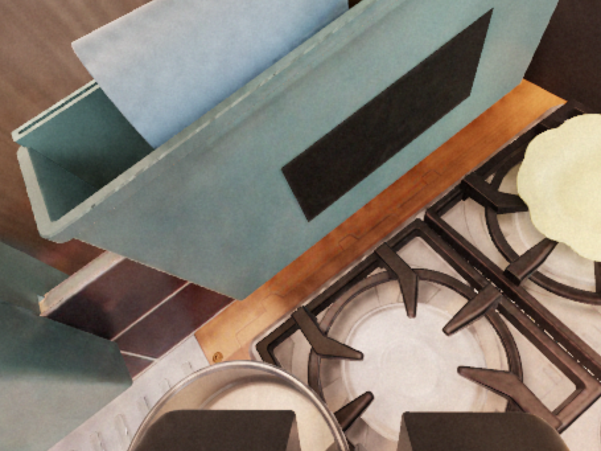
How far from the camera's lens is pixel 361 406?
17.2cm

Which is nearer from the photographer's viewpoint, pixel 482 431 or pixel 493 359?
pixel 482 431

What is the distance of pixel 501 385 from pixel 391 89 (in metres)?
0.147

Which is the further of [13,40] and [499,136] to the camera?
[499,136]

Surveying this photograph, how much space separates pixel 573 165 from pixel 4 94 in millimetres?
349

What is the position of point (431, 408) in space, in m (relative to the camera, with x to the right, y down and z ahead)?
(0.070, 0.096, 0.172)

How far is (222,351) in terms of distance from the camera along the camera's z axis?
243mm

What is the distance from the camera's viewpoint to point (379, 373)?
0.617ft

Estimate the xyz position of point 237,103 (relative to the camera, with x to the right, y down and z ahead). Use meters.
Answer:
(-0.017, -0.034, 0.103)

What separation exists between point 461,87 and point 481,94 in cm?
2.9

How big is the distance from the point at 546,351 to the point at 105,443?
276 millimetres

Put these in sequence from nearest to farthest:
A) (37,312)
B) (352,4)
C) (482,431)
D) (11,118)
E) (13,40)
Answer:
(482,431), (352,4), (37,312), (13,40), (11,118)

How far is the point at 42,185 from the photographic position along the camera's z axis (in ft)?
0.371

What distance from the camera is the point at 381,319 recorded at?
203mm

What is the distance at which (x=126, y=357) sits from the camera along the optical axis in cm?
23.3

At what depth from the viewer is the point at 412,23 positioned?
124 millimetres

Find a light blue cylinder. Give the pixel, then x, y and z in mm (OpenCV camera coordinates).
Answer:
(173, 54), at (-31, -43, 96)

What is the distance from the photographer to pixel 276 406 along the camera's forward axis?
16.0cm
